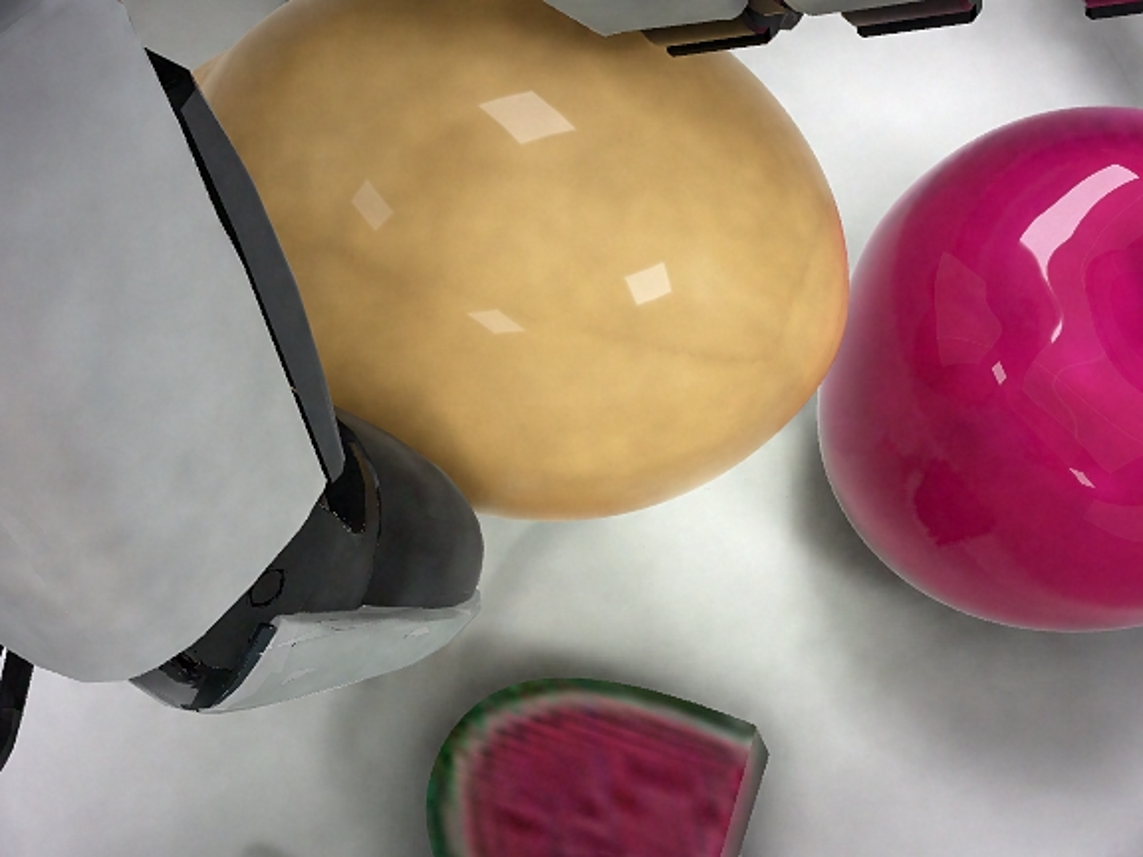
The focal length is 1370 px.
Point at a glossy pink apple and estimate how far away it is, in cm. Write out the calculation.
Location: (1076, 475)
Edges: (1083, 107), (1083, 632)
Size in the image = 632 − 107 = 525 px
Physical size ≈ 7.8 cm
Distance = focal length × physical size ÷ size in the image = 1370 × 7.8 ÷ 525 = 20.4 cm
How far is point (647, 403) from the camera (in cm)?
14.4
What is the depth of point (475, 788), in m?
0.198
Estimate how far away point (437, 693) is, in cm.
22.3
